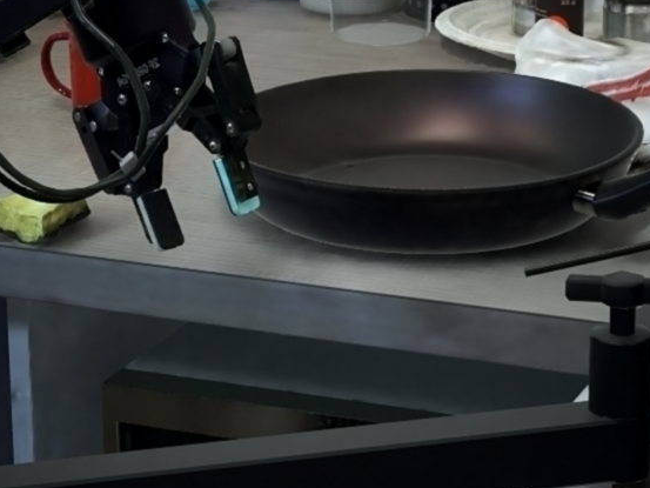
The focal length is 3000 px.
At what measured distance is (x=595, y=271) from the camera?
2.00 meters

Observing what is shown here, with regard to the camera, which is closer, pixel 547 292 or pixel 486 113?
pixel 547 292

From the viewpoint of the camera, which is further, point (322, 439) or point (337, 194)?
point (337, 194)

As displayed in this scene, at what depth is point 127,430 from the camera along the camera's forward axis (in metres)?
2.15

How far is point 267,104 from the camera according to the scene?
2220mm

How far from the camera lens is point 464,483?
1125mm

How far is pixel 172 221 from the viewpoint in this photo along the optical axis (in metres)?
1.88

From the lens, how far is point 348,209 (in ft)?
6.56

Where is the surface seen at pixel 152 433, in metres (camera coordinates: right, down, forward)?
(-0.124, 0.135, 2.144)

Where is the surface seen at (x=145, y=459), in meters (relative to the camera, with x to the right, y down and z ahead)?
(-0.066, 0.079, 1.102)

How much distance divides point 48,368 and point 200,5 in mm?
502

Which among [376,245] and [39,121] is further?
[39,121]

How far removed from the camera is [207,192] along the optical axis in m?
2.18

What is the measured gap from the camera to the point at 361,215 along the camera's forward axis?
6.562 feet

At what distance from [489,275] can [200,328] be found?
333mm

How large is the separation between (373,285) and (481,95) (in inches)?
12.88

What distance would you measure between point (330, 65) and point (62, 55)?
0.760 feet
